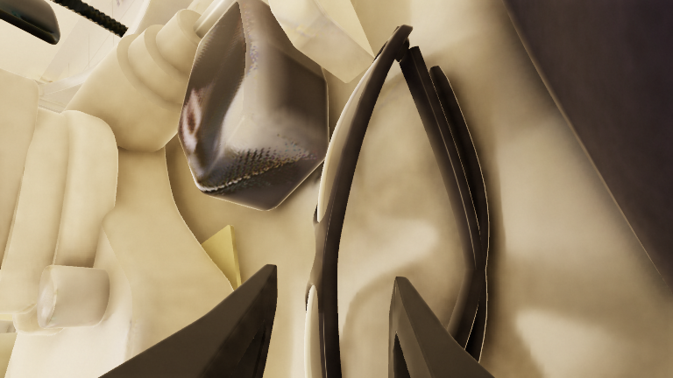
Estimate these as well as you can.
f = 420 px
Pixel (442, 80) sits 140 millimeters from the camera.
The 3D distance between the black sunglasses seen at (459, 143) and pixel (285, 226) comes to 84 millimeters.
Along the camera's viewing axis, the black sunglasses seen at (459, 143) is 131 millimeters out.
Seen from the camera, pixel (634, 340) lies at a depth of 99 millimeters.
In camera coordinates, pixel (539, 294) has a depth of 114 millimeters.
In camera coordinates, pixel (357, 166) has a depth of 163 millimeters.
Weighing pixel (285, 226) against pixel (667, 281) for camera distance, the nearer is pixel (667, 281).
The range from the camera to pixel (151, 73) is 207 millimeters.
